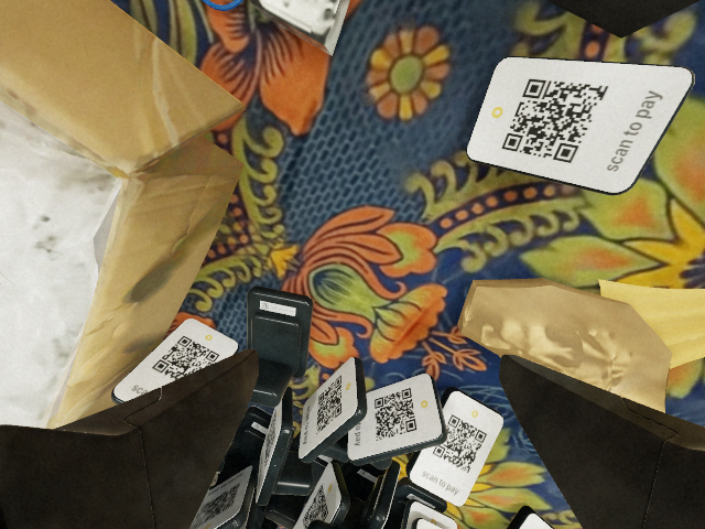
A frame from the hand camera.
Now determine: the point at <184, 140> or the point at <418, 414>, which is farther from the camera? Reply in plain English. The point at <418, 414> sits farther back.
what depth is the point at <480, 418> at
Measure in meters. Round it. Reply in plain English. 0.45 m.
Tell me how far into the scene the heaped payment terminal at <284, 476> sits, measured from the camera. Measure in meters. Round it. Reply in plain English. That's 0.48 m.
